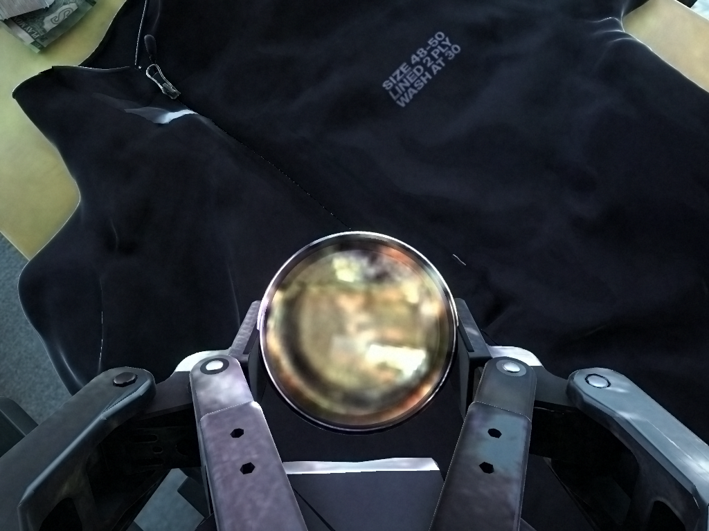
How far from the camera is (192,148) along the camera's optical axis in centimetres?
27.7

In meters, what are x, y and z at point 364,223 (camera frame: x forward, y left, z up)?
(0.286, -0.006, 0.027)

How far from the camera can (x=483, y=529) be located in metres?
0.064

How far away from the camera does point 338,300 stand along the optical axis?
5.33 inches

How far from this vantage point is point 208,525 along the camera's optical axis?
74 mm

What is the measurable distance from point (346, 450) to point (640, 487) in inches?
7.31

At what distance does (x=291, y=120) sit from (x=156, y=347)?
0.542 feet

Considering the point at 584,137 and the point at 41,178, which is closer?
the point at 584,137

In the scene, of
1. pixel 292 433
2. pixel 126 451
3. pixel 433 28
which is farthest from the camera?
pixel 433 28

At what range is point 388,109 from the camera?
11.62 inches

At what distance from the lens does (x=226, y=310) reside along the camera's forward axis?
273mm

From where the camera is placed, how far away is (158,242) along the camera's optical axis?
0.274 m

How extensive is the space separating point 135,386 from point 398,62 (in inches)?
10.50

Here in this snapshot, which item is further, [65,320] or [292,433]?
[65,320]

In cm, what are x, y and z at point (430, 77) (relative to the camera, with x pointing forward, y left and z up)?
(29.7, -5.0, 12.5)

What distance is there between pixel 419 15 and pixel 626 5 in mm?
152

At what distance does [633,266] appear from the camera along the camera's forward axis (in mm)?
269
